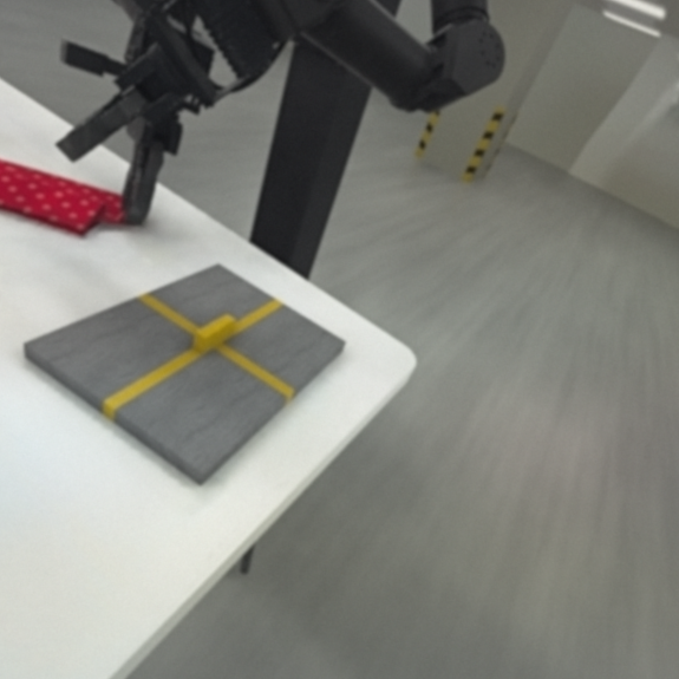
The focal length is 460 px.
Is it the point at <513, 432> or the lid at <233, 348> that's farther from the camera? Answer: The point at <513, 432>.
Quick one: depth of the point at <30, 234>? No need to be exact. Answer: 64cm.
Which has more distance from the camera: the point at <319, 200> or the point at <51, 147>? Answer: The point at <319, 200>.
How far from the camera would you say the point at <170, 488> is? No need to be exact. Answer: 42cm.
